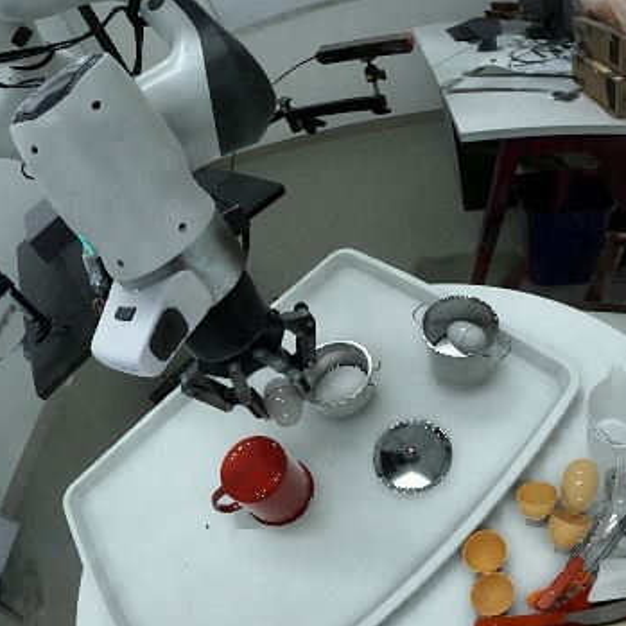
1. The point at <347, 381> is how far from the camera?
54.6 centimetres
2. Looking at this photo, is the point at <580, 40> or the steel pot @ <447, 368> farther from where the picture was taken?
the point at <580, 40>
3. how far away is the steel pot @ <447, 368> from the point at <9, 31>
75.9 centimetres
